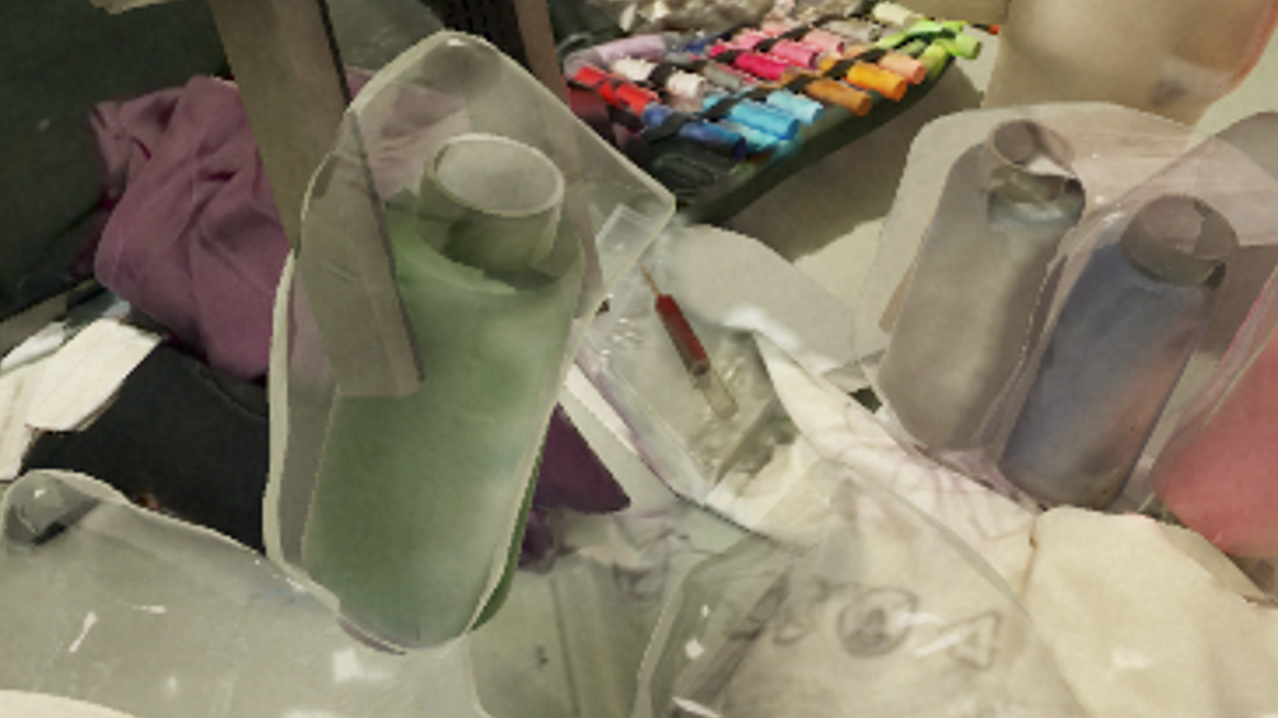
Give your best guess for how wide the green thread cone located at (362, 506) is.

57 mm

what is distance between the blue thread cone located at (1122, 351) and the thread cone located at (968, 278)

49 mm

Which sits further from the lens, the green thread cone located at (362, 506) or the thread cone located at (968, 278)?

the thread cone

